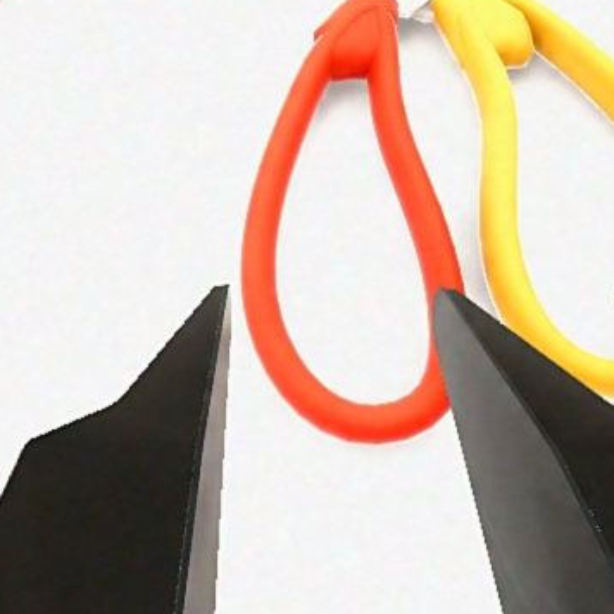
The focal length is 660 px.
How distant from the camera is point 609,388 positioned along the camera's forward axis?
0.125m

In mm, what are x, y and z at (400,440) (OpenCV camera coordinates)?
(17, 23, 122)

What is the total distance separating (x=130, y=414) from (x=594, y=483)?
0.032m

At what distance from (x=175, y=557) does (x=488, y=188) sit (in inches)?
4.44

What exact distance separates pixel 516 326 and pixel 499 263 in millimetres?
13

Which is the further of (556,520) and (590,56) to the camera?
(590,56)

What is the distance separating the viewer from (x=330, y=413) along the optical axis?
0.391ft

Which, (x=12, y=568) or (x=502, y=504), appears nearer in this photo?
(x=12, y=568)

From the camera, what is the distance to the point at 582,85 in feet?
0.490

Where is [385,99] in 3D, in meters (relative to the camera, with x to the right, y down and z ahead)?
(0.017, -0.045, 0.139)

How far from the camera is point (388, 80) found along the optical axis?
13.9 centimetres

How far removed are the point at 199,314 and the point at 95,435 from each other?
0.075ft

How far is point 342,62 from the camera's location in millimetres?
143

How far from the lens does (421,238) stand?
0.432 ft

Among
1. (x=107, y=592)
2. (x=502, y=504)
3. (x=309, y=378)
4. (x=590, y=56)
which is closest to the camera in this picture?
(x=107, y=592)

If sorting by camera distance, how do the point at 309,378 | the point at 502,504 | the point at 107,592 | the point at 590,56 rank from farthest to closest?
the point at 590,56 > the point at 309,378 > the point at 502,504 > the point at 107,592

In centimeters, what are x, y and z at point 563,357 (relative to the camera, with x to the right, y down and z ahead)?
(4.6, 0.9, 12.5)

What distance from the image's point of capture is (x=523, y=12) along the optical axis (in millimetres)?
148

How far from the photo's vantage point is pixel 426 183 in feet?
0.437

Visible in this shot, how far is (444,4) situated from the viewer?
149 mm

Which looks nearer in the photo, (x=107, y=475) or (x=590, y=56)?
(x=107, y=475)
